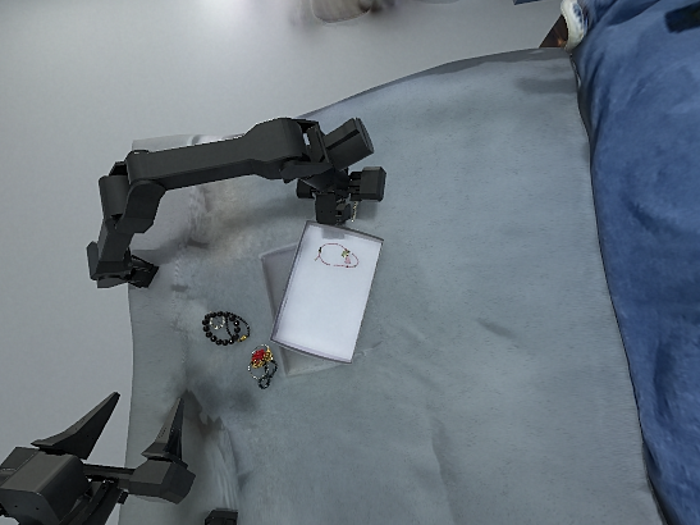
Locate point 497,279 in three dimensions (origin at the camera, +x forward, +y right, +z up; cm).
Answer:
(66.4, 35.8, -4.1)

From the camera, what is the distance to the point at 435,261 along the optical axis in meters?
0.678

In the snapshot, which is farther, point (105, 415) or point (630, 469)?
point (630, 469)

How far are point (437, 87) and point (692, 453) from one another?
0.957 m

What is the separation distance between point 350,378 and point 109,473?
440 millimetres

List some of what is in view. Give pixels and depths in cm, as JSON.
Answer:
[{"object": "box lid", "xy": [330, 325], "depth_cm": 65.6}, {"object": "large black bead bracelet", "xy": [232, 339], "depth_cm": 64.9}]

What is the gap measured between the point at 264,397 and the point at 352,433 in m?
0.221

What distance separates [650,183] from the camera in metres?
0.604

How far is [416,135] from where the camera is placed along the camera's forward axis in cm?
71.3

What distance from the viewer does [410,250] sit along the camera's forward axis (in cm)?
68.6

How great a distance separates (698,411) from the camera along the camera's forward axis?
0.547 metres

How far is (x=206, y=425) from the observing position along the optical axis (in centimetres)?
64.0

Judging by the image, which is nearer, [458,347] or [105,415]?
[105,415]

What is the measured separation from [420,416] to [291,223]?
564 mm

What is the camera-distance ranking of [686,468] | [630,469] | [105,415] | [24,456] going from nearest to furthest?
1. [24,456]
2. [105,415]
3. [686,468]
4. [630,469]

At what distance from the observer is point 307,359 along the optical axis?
651mm

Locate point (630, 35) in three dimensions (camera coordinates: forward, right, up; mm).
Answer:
(604, 616, 500)

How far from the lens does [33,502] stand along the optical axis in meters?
0.227
